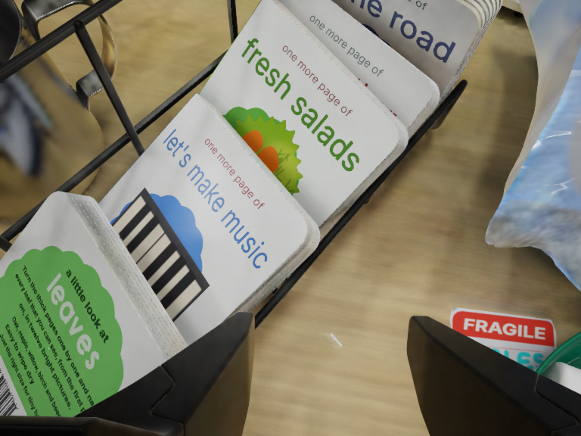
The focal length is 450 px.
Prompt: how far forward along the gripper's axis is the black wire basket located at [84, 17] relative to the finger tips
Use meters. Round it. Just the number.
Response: 0.06

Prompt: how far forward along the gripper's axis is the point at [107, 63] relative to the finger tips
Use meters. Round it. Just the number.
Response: 0.14

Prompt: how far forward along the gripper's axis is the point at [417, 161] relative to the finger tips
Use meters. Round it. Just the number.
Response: 0.16

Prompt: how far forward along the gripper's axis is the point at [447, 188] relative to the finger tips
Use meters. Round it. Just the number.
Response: 0.15

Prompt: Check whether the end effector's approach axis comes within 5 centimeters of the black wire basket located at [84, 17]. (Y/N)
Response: N.

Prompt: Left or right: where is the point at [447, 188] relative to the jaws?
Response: right

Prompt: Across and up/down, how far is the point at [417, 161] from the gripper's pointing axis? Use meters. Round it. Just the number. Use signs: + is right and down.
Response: 0.06, -0.02

